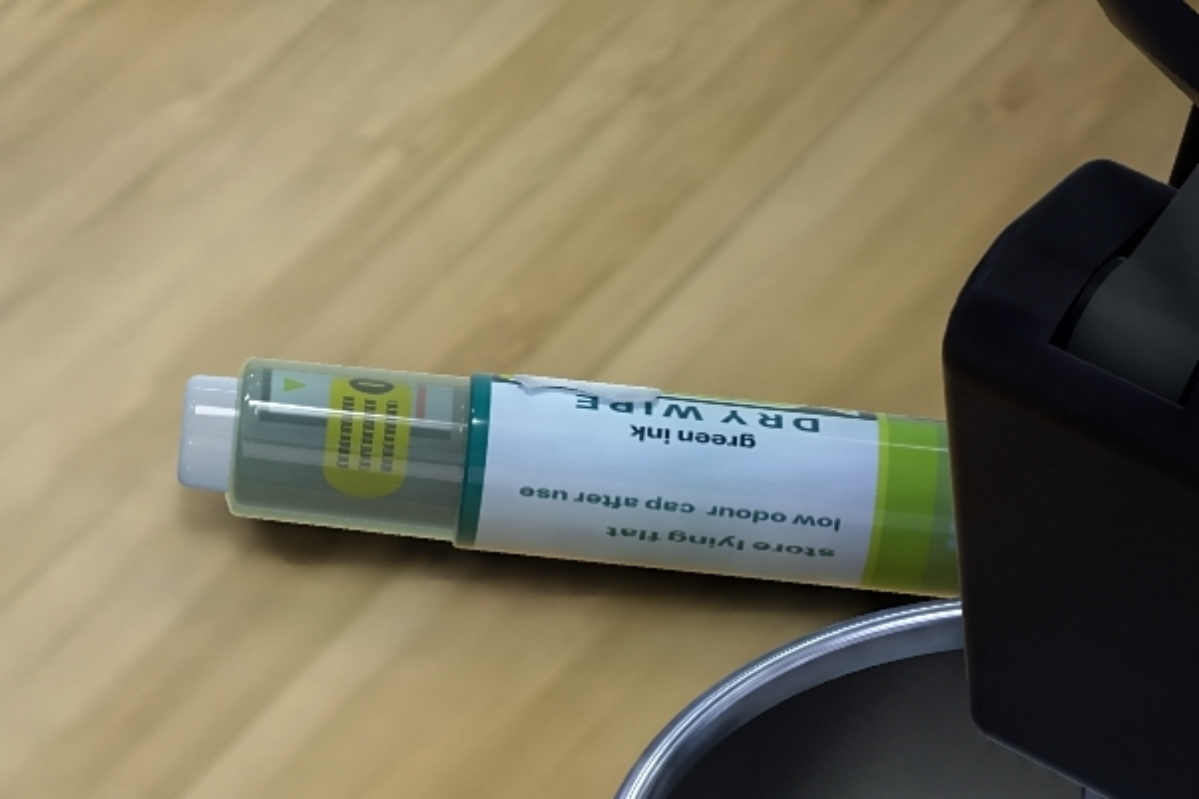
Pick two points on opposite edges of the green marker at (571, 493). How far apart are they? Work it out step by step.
True size ≈ 2.0 cm
Opposite edges: (565, 557), (583, 380)
Apparent size = √((583 − 565)² + (557 − 380)²) = 178 px
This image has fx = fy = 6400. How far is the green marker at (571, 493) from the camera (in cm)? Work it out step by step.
Distance = focal length × true size / apparent size = 6400 × 2.0 / 178 = 71.9 cm
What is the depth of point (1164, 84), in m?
0.79
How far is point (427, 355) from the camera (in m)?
0.74
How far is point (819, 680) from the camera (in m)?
0.55
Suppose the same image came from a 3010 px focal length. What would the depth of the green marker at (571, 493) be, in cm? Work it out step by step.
Distance = focal length × true size / apparent size = 3010 × 2.0 / 178 = 33.8 cm
